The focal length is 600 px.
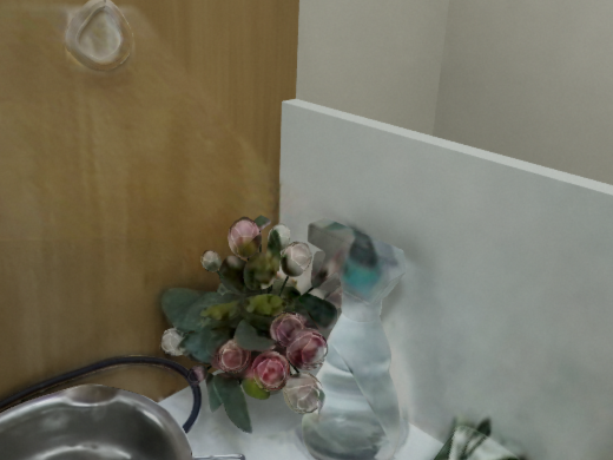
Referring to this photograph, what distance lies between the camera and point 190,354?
479 millimetres

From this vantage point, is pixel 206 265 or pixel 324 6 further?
pixel 324 6

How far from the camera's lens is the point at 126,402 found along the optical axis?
366mm

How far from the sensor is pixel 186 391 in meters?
0.557

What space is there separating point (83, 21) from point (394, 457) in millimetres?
395

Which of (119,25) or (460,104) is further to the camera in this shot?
(460,104)

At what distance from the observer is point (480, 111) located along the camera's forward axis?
50.37 inches

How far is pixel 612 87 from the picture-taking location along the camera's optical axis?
1.079 meters

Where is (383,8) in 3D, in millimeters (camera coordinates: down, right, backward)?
(-416, 146, -1104)

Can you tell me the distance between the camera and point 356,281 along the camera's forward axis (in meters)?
0.435

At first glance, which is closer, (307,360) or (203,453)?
(307,360)

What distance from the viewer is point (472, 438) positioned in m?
0.471

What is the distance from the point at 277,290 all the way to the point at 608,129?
86.9 cm

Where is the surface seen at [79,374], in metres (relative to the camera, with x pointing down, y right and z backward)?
(0.107, -0.169, -0.463)

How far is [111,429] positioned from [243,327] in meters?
0.122

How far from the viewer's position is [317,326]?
476 mm

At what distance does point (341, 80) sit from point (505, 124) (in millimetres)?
397
